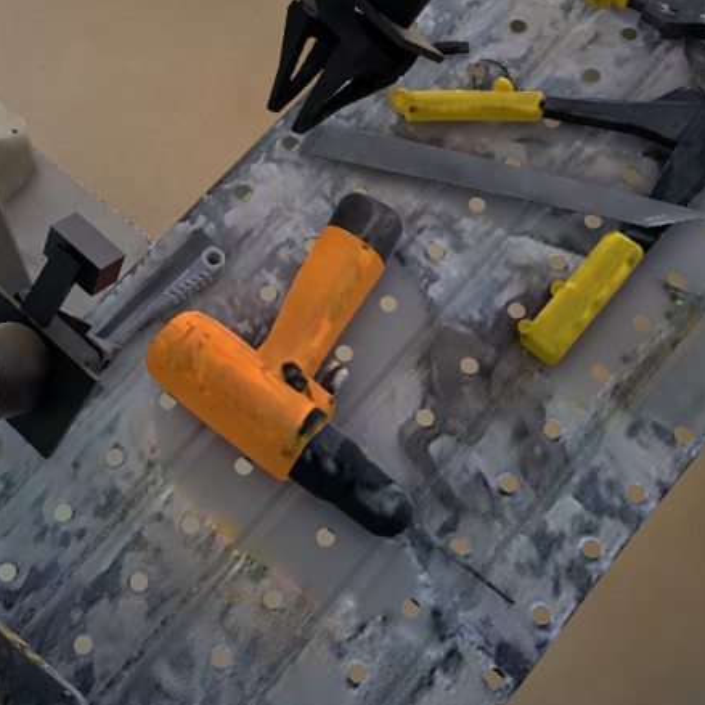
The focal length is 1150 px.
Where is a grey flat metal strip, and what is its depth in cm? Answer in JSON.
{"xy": [562, 198], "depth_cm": 82.0}
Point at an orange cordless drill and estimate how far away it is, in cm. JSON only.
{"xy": [288, 395], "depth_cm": 74.2}
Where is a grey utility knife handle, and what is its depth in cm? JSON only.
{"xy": [188, 283], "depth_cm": 81.8}
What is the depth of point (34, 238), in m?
1.917
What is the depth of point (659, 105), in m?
0.847
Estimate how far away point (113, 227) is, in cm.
192.2
